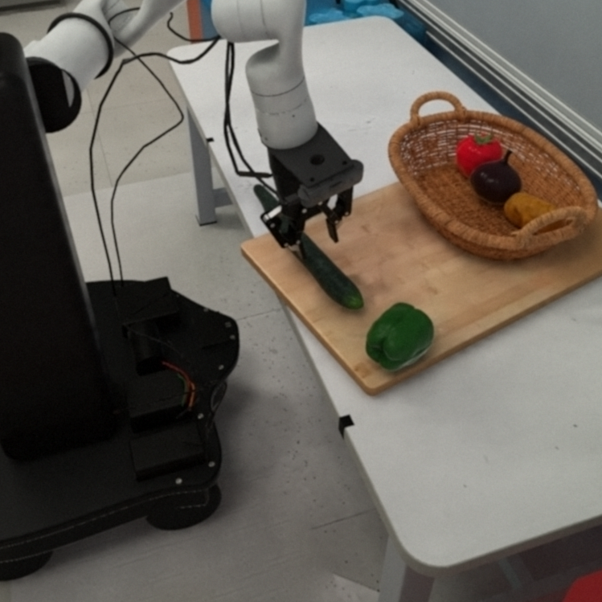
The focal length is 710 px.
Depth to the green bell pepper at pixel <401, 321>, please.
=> 936 mm
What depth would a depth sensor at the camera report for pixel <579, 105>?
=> 1576 mm
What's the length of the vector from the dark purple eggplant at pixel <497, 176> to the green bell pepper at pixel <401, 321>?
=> 384 mm
